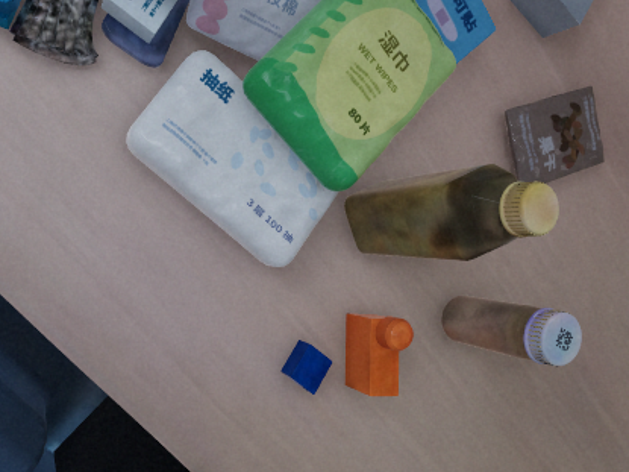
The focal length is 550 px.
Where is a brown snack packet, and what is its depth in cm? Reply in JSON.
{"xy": [557, 129], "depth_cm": 53.8}
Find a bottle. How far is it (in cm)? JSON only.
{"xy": [425, 219], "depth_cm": 37.7}
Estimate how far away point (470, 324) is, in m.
0.475
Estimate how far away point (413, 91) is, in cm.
40.0
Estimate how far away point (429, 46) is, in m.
0.404
